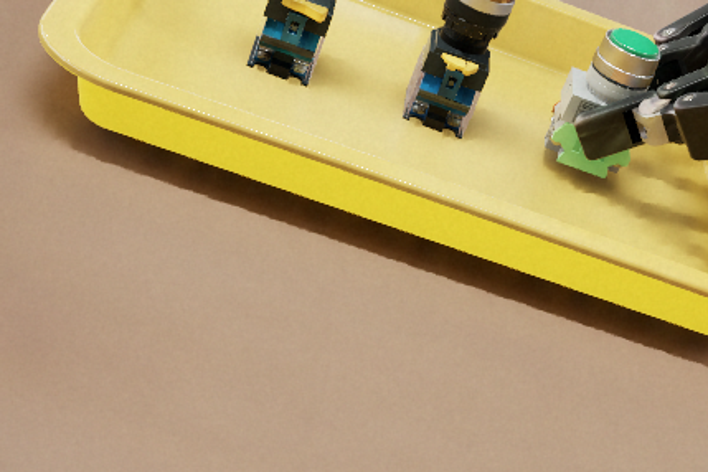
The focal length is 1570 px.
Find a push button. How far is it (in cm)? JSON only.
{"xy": [286, 22], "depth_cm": 68.2}
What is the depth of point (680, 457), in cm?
55.7
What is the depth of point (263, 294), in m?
0.55
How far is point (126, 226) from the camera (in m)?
0.56
